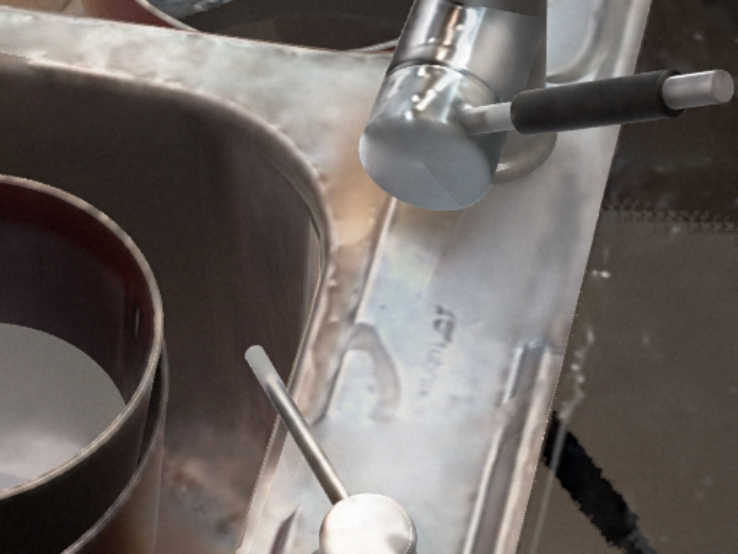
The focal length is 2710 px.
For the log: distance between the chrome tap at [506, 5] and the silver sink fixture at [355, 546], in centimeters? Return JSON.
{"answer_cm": 18.7}

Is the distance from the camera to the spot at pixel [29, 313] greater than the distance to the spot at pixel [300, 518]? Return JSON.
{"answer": true}

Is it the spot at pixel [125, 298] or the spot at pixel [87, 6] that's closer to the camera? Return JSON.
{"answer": "spot at pixel [125, 298]"}

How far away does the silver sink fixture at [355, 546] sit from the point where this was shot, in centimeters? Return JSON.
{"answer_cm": 74.4}

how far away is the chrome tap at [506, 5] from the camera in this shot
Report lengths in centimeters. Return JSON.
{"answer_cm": 83.4}

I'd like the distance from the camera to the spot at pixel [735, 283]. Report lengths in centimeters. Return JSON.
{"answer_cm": 82.7}

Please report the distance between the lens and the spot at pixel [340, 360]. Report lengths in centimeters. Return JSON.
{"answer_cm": 84.1}

